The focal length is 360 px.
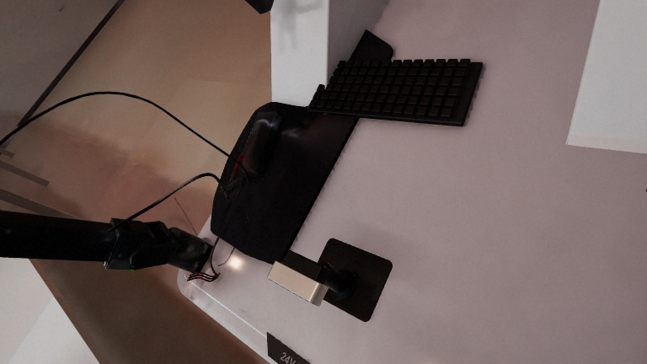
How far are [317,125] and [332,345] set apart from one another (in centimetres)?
37.3

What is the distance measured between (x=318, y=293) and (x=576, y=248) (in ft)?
0.925

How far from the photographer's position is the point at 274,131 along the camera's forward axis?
2.267 feet

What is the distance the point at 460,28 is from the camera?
617 millimetres

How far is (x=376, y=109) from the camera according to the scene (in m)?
0.587

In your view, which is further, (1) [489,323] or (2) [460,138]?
(2) [460,138]

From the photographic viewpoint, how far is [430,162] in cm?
52.0

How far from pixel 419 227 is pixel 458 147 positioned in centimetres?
13.2

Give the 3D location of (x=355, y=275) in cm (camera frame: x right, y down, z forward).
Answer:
(4.4, 12.8, 48.9)

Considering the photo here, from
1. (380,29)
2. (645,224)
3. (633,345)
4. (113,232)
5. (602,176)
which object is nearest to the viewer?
(633,345)

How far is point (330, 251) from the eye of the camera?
20.76 inches

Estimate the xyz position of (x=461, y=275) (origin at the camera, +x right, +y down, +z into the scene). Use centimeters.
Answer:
(16.4, 11.2, 42.7)

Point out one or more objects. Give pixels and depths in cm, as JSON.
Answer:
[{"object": "keyboard", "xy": [358, 98], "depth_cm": 61.7}, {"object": "black mat", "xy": [311, 147], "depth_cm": 63.9}]

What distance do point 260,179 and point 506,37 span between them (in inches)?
18.55

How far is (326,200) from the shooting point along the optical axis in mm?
581

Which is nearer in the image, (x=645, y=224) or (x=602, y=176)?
(x=645, y=224)

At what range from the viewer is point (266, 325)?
1.718 ft

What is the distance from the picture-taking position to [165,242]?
598 millimetres
